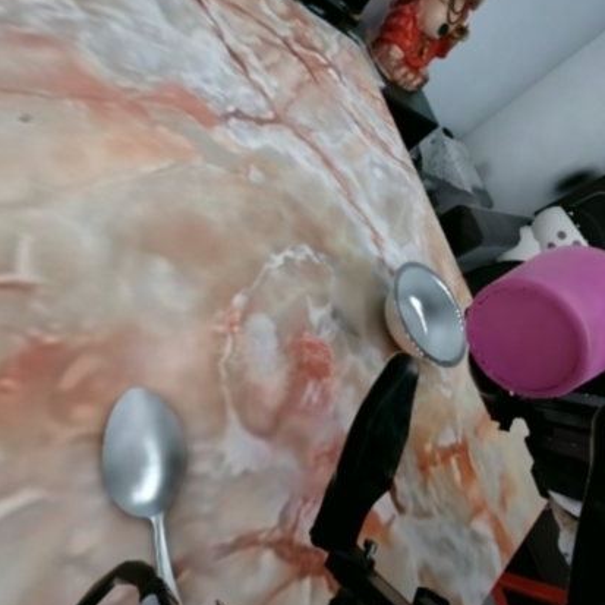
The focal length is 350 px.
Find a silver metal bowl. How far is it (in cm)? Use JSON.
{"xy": [429, 302], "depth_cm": 44.6}
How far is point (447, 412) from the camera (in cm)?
40.1
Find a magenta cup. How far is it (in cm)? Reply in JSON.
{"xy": [577, 298], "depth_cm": 14.6}
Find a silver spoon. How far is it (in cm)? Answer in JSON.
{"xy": [154, 475], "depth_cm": 19.2}
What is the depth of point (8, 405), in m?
0.178
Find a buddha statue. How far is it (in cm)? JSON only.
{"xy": [409, 30], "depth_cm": 121.9}
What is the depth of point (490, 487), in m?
0.393
